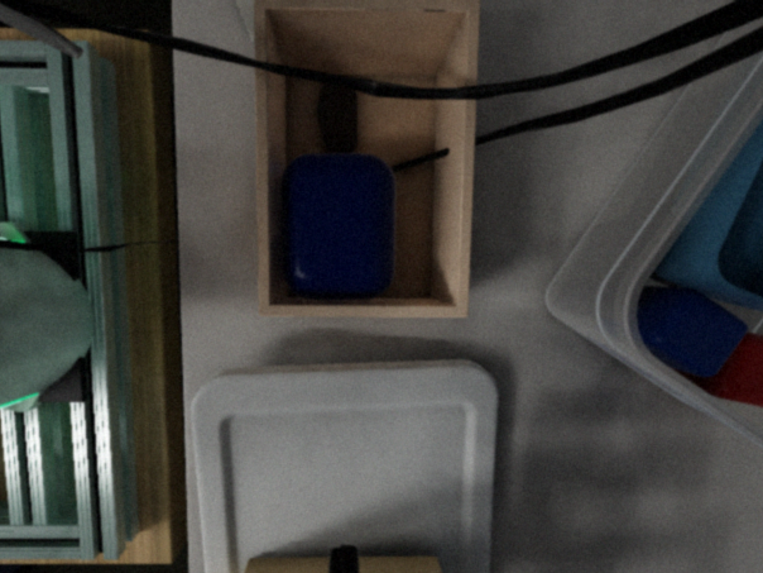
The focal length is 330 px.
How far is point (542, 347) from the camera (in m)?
0.252
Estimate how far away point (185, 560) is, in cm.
121.4
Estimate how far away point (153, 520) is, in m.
0.398
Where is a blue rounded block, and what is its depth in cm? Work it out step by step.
Location: (346, 234)
Edges: (338, 153), (338, 299)
Size in the image = 299 − 153 = 146 px
True size ≈ 8.3 cm
Distance from the camera = focal length × true size ÷ size in the image = 330 × 8.3 ÷ 146 = 18.8 cm
